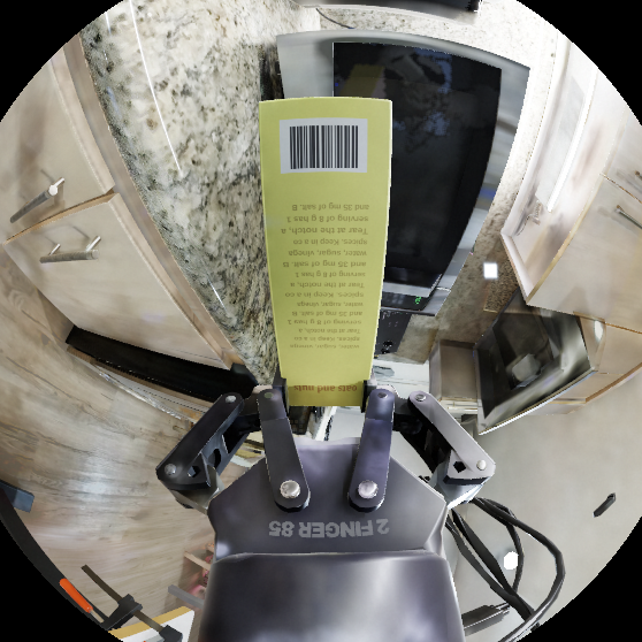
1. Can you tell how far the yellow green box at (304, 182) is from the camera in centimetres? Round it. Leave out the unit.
8
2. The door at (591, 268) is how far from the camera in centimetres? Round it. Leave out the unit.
37
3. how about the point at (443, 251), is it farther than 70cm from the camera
No.
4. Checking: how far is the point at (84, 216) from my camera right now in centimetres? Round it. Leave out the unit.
19
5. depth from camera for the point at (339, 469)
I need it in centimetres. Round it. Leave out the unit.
8
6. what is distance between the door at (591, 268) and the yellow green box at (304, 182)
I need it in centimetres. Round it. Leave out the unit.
72
